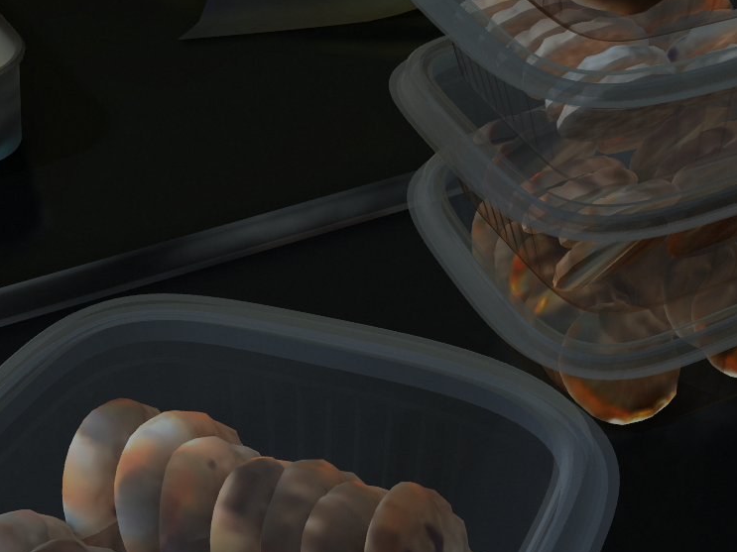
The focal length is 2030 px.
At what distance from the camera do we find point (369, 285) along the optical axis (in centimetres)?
75.2

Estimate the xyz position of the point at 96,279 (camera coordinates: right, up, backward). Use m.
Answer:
(-0.100, -0.001, -0.753)

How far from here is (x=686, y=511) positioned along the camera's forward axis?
639 millimetres

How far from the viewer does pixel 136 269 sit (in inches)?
29.86

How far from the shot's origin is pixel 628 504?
0.643 metres

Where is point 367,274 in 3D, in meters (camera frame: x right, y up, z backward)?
(0.000, 0.001, -0.759)

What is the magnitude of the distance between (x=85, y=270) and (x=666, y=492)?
0.772 feet

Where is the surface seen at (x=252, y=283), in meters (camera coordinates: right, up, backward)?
(-0.043, -0.003, -0.757)

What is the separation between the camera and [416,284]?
0.752 meters

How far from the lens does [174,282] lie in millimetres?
759

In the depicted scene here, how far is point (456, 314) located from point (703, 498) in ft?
0.428

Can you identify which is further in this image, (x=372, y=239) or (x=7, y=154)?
(x=7, y=154)

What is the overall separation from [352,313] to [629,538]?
0.154 meters

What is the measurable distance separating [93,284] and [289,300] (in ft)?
0.240

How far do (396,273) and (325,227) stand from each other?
0.138 ft

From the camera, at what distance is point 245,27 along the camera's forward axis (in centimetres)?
93.4

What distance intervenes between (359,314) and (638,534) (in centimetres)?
15.3

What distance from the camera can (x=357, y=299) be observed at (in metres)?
0.745

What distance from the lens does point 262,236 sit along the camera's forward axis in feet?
2.546

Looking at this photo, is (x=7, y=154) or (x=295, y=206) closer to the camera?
(x=295, y=206)
